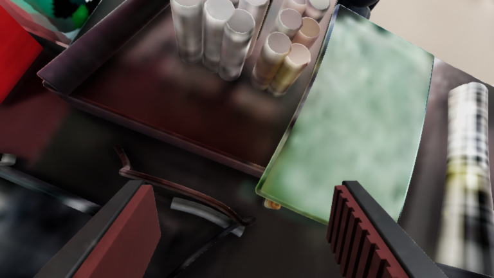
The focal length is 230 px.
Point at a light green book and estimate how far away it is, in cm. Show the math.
Location: (375, 142)
Edge pixels: (300, 100), (417, 151)
Apparent size = √((417 − 300)² + (151 − 100)²) = 128 px
Real size ≈ 9.1 cm
Distance = focal length × real size / apparent size = 230 × 9.1 / 128 = 16.4 cm
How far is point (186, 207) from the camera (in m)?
0.161
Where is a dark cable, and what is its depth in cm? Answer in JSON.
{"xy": [128, 170], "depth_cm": 11.7}
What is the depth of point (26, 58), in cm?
16.4
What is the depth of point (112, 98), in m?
0.141
